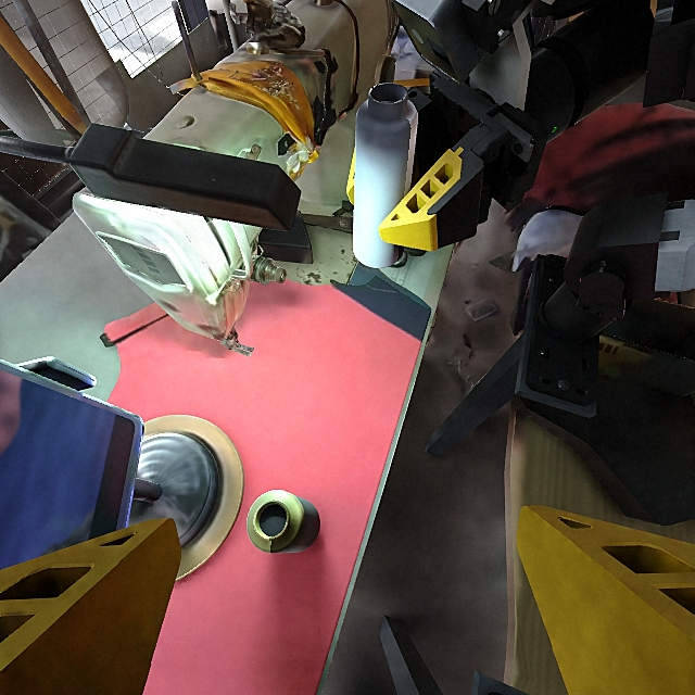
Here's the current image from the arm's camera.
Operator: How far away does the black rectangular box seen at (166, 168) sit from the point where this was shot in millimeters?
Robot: 136 millimetres
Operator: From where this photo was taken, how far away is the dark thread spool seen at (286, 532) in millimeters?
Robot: 211 millimetres
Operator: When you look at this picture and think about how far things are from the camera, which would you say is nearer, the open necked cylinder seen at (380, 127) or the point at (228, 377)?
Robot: the open necked cylinder seen at (380, 127)
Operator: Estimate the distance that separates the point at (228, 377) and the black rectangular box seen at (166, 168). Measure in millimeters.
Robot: 271 millimetres
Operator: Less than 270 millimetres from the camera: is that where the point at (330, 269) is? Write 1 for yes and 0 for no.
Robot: 0
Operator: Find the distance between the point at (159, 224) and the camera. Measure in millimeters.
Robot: 196 millimetres
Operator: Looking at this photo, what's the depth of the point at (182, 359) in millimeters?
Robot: 389 millimetres
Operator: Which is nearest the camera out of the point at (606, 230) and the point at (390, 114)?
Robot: the point at (390, 114)
